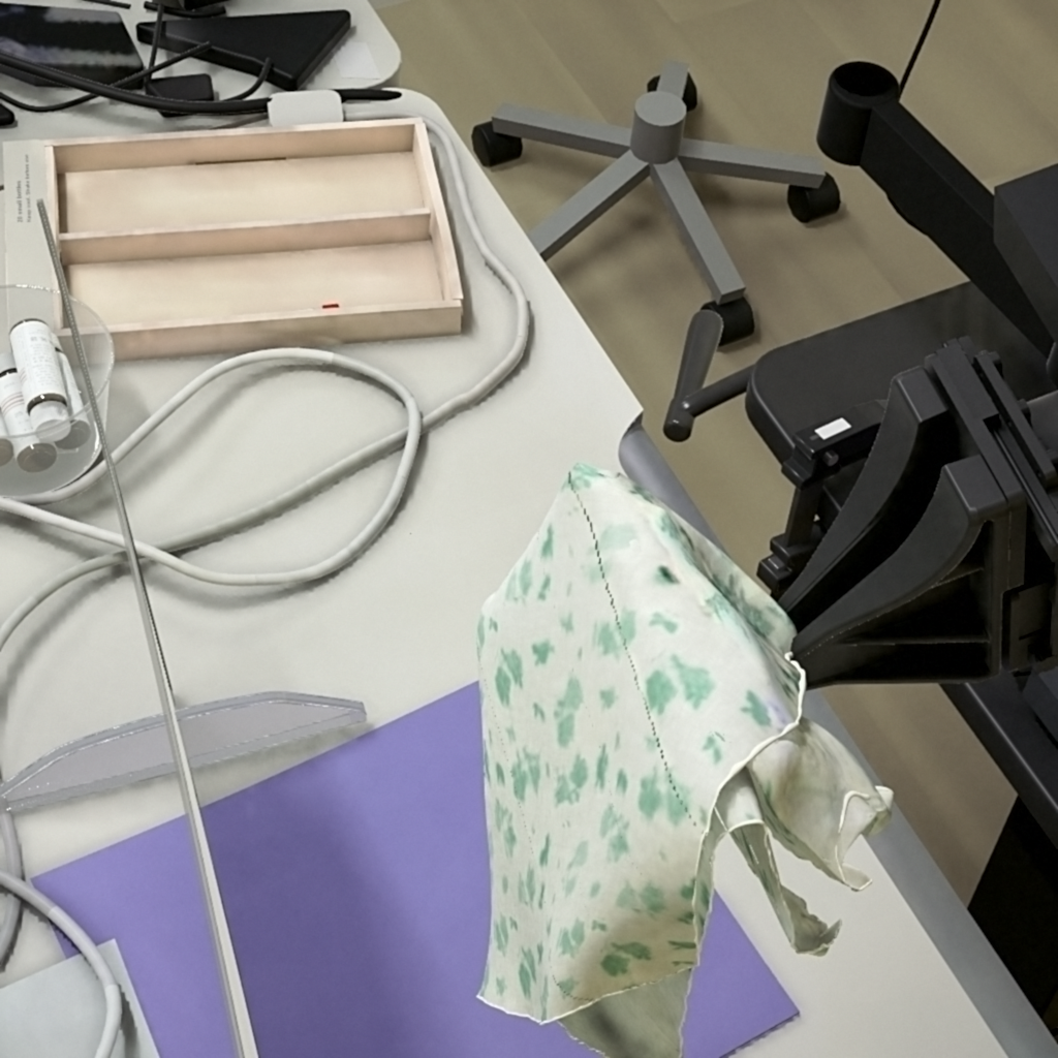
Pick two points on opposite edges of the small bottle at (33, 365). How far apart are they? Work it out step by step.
True span ~ 2.4 cm
Edge pixels: (17, 370), (57, 360)
Apparent span = sqrt((57 - 17)**2 + (370 - 360)**2) = 41 px
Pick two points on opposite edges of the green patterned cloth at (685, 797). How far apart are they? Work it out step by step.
True span ~ 16.5 cm
Edge pixels: (685, 520), (685, 1021)
Apparent span = 1021 - 520 = 501 px
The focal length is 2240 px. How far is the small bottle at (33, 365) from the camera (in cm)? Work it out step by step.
Depth = focal length * true span / apparent span = 2240 * 2.4 / 41 = 131.1 cm
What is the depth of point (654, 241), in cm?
253.2
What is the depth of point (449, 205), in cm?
151.0
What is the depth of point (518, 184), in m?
2.576
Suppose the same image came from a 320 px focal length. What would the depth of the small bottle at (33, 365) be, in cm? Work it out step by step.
Depth = focal length * true span / apparent span = 320 * 2.4 / 41 = 18.7 cm
